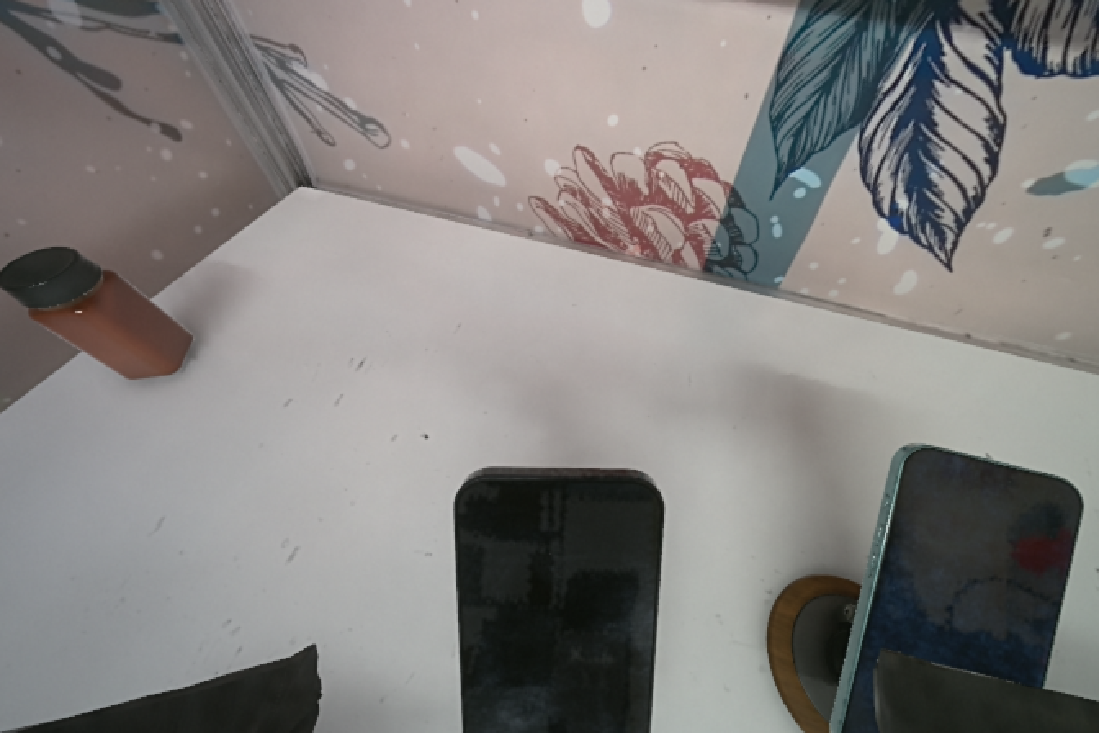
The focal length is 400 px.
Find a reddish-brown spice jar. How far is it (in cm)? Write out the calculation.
Pixel: (151, 332)
Endpoints: (92, 357), (136, 288)
Size in pixels = √((136 - 92)² + (357 - 288)²) = 82 px
Actual size ≈ 6.1 cm
Depth = focal length · actual size / size in pixels = 400 · 6.1 / 82 = 29.8 cm
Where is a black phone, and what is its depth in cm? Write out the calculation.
Pixel: (581, 547)
Endpoints: (458, 643), (655, 643)
Size in pixels = 655 - 458 = 197 px
Actual size ≈ 7.1 cm
Depth = focal length · actual size / size in pixels = 400 · 7.1 / 197 = 14.4 cm
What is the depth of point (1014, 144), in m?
0.31
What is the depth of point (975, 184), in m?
0.34
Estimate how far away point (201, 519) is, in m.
0.28
